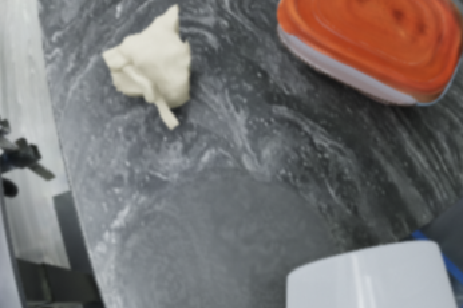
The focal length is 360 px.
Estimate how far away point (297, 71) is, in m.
0.30
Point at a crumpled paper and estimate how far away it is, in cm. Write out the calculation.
Pixel: (147, 54)
Edge pixels: (137, 33), (183, 103)
Size in pixels = √((183 - 137)² + (103 - 33)²) = 84 px
Actual size ≈ 6.6 cm
Depth = focal length · actual size / size in pixels = 360 · 6.6 / 84 = 28.3 cm
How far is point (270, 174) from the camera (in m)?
0.26
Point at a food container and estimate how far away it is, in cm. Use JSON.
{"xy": [394, 98], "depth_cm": 23.9}
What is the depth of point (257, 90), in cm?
28.9
